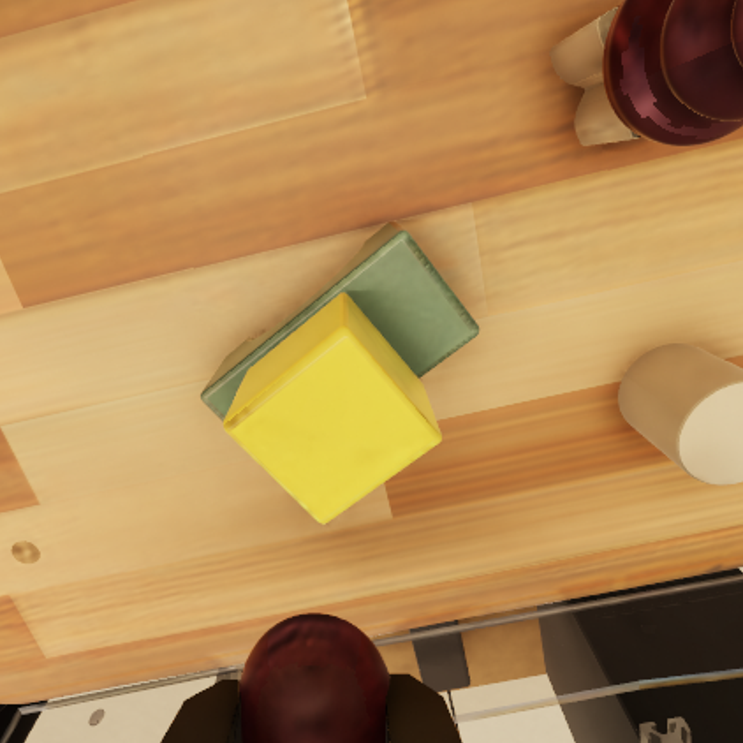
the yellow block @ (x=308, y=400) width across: 3.6 centimetres
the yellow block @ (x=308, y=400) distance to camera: 9.0 centimetres
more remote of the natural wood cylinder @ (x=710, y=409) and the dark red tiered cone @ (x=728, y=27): the natural wood cylinder
